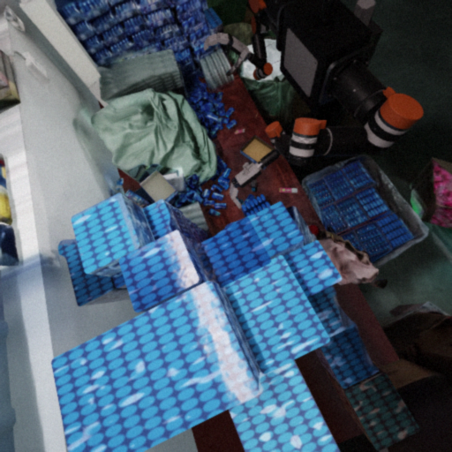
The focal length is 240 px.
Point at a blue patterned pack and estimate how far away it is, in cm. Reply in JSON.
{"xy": [111, 229], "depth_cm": 60.1}
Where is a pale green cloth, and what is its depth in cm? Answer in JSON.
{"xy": [133, 133], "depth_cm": 117.1}
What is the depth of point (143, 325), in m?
0.523
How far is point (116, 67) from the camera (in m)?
1.352
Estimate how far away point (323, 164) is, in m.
1.690
